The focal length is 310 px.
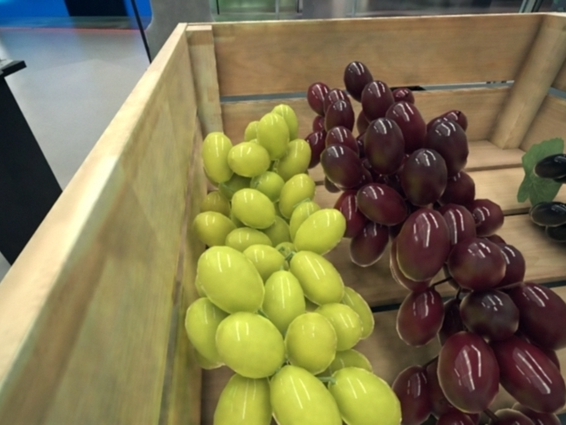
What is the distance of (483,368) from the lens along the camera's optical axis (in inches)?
4.12

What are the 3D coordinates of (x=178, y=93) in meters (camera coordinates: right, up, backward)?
(-0.061, 0.069, -0.177)

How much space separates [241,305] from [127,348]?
0.039 m

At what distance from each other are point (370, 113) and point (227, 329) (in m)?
0.146

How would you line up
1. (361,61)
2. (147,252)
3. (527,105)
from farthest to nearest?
(527,105), (361,61), (147,252)

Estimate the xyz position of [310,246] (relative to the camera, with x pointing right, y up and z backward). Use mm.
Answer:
(13, -16, -144)

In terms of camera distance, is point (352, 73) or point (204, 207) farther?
point (352, 73)

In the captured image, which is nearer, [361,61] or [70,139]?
[361,61]

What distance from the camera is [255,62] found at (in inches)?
11.45

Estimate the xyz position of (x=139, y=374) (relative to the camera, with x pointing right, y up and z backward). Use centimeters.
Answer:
(-3.4, -3.8, -7.2)

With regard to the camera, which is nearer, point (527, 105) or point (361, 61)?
point (361, 61)

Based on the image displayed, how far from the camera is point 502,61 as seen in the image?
0.335 m

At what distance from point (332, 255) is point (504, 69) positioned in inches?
11.57

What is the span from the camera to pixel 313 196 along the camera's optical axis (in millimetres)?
169

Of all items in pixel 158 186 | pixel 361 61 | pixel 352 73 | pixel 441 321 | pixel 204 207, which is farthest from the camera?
pixel 361 61

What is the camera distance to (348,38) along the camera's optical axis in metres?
0.293

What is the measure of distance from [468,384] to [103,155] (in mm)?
128

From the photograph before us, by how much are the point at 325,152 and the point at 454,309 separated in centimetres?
9.4

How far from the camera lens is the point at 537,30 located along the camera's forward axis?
1.049 feet

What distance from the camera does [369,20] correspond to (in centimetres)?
28.7

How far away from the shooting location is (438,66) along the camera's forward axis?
325 mm

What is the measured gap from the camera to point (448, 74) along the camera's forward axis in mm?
333

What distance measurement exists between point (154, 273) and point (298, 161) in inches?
4.46
